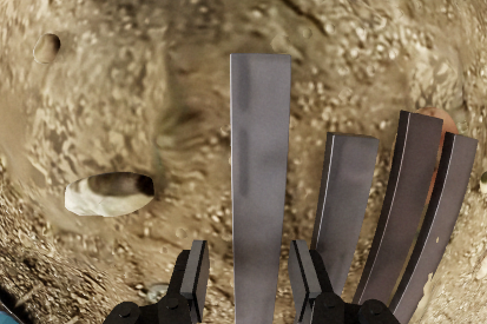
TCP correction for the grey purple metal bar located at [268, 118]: 0.007 m to the right / 0.070 m up
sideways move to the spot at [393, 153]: 0.075 m to the right
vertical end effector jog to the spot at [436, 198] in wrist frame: 0.030 m up
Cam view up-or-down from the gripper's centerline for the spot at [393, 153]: up
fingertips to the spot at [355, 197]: 0.062 m
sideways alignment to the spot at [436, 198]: 0.112 m to the right
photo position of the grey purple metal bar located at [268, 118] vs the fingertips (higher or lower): higher
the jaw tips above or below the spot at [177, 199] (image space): below
